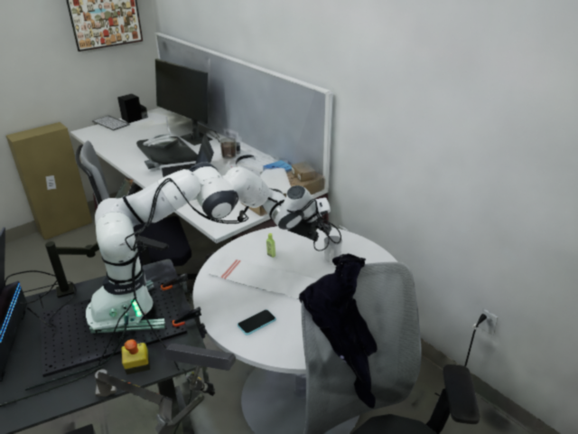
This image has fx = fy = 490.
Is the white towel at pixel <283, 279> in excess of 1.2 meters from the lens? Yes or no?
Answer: Yes.
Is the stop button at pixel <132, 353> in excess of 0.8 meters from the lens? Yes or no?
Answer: Yes.
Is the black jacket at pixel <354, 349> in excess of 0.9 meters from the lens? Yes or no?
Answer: Yes.
